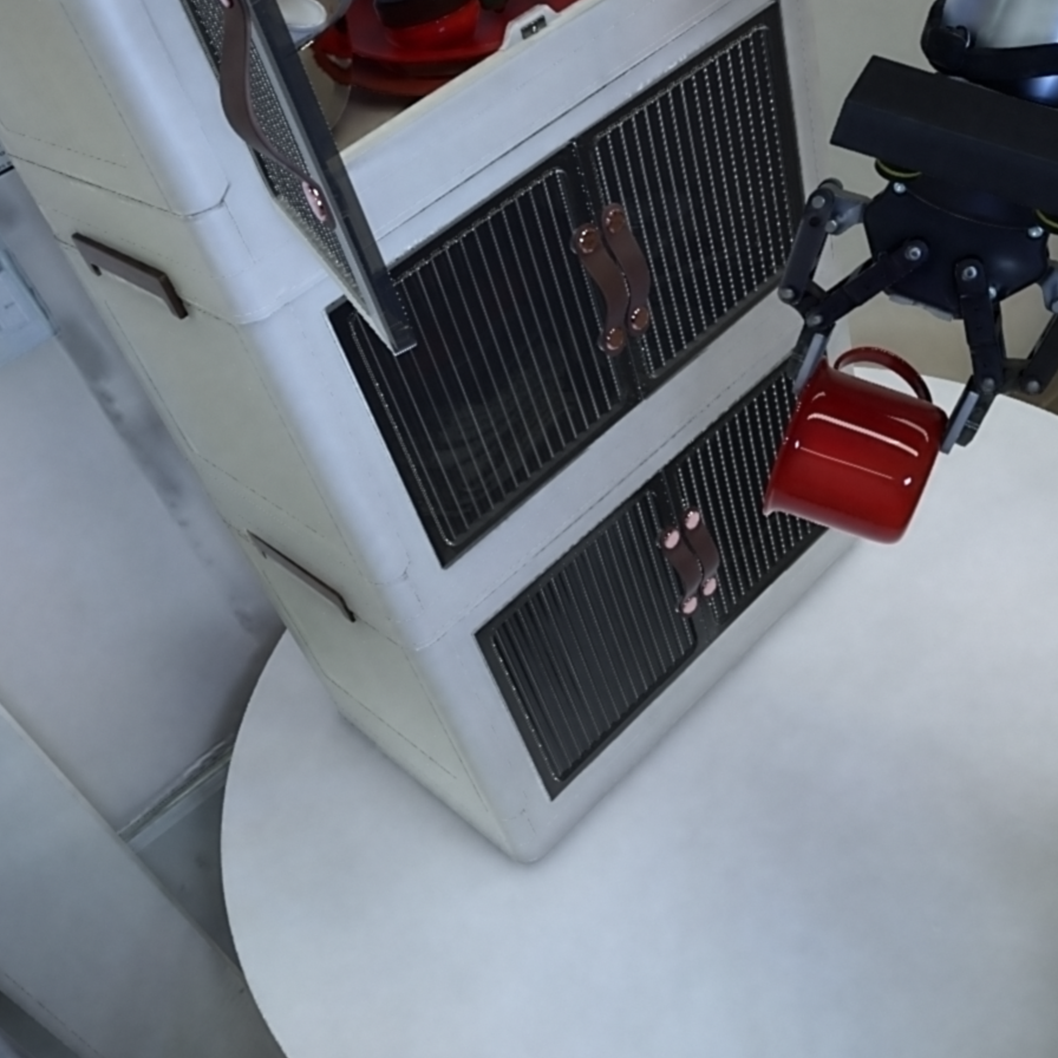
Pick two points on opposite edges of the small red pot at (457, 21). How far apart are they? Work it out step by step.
Physical size ≈ 5.5 cm
Edges: (402, 45), (478, 16)
Size in pixels = √((478 − 402)² + (45 − 16)²) = 81 px
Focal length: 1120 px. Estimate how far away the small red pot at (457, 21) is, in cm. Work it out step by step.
Depth = focal length × physical size ÷ size in pixels = 1120 × 5.5 ÷ 81 = 76.0 cm
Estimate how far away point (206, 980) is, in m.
1.252
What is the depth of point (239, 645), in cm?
127.7
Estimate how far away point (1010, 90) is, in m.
0.450
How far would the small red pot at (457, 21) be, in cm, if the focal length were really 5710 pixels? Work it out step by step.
Depth = focal length × physical size ÷ size in pixels = 5710 × 5.5 ÷ 81 = 387.7 cm
